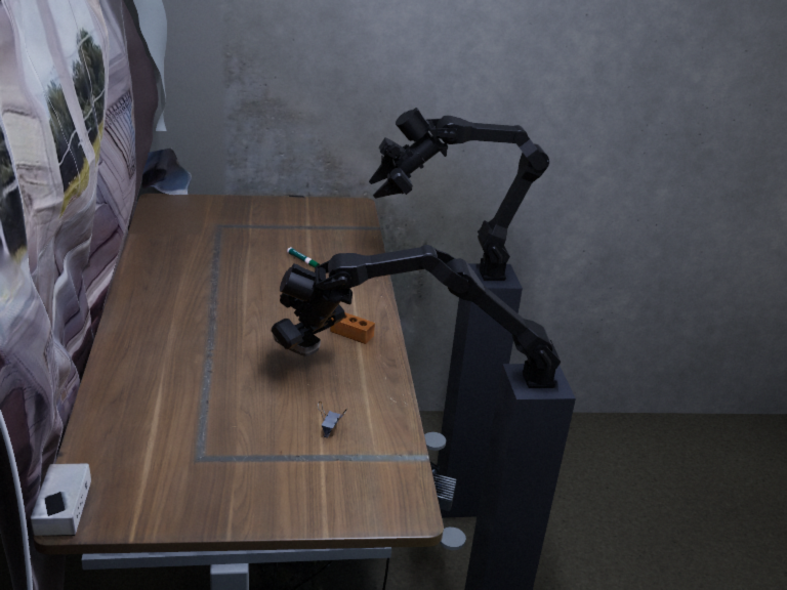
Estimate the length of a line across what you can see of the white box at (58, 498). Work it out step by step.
Actual size ~ 8.1 cm
Opposite edges: (39, 493), (83, 506)
Size in pixels = sqrt((83 - 39)**2 + (506 - 493)**2) = 46 px
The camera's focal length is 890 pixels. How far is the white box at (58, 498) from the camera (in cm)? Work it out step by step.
Depth = focal length * actual size / size in pixels = 890 * 8.1 / 46 = 156.7 cm
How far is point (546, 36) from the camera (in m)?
2.696
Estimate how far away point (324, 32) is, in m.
2.634
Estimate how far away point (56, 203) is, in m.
1.704
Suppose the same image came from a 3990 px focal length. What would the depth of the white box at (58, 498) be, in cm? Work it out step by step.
Depth = focal length * actual size / size in pixels = 3990 * 8.1 / 46 = 702.6 cm
